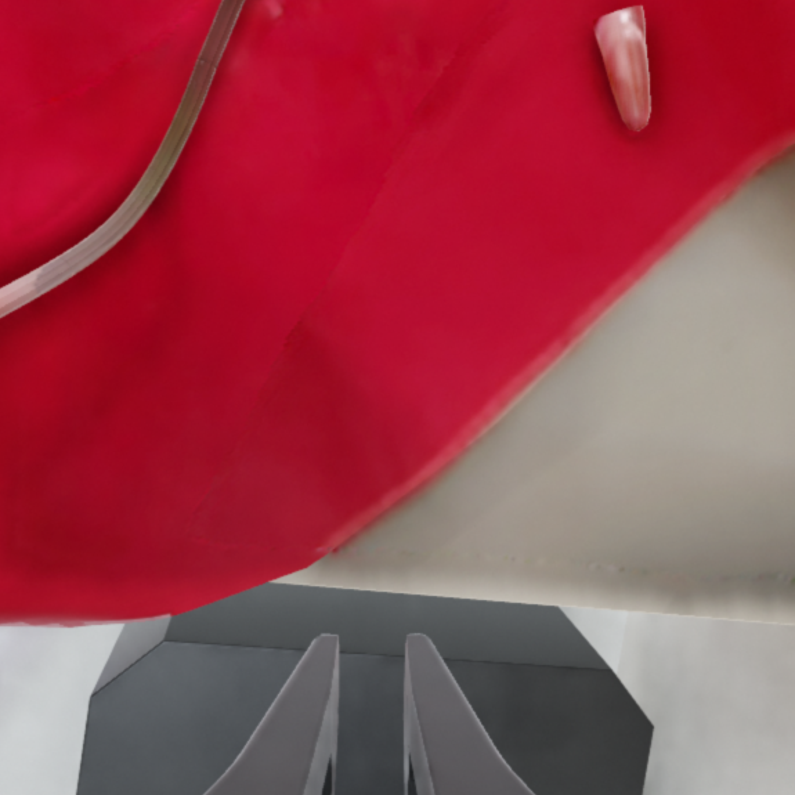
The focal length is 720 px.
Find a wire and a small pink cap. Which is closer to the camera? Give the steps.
Wire: at (93, 246), depth: about 14.8 cm
Small pink cap: at (629, 51), depth: about 17.6 cm
Depths: 14.8 < 17.6
Closer: wire
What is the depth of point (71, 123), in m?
0.156
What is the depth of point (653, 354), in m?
0.195
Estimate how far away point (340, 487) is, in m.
0.182
